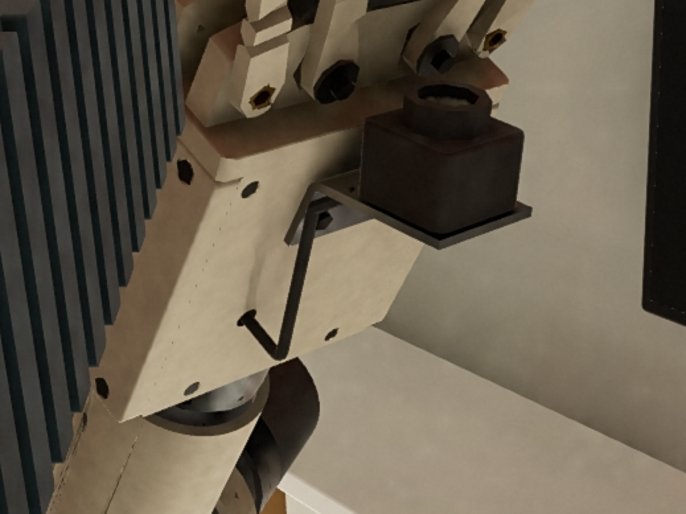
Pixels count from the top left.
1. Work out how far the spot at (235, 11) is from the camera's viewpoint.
Approx. 12.4 inches
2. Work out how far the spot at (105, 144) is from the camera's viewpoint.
Approx. 3.3 inches
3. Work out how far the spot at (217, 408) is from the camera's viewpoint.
Approx. 15.3 inches
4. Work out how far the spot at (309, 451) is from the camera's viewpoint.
Approx. 41.4 inches
